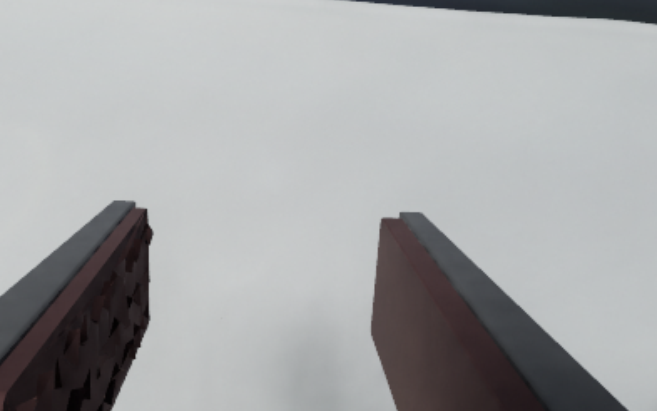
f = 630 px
Let me know the depth of the point at (81, 196). [inches] Roughly is fine.
Answer: Roughly 7in
How far from the camera would you say the point at (417, 7) is, in inches? Roughly is fine.
Answer: Roughly 9in
Which sits closer to the camera, the point at (433, 65) or the point at (132, 192), in this frame?
Answer: The point at (132, 192)
